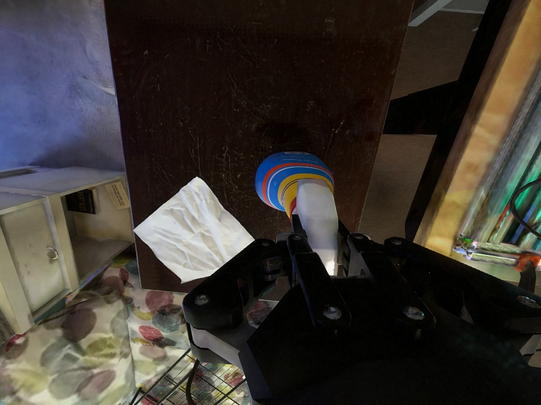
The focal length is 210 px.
Operator: How much further along its pointing direction must the tool tip go to reach the level of the white napkin at (194, 246) in m? Just the number.
Robot: 0.255
Operator: To point the jaws dead-on at the white napkin at (194, 246), how much should they move horizontally and vertically in the end effector's frame in m?
Robot: left: 0.201, down: 0.174
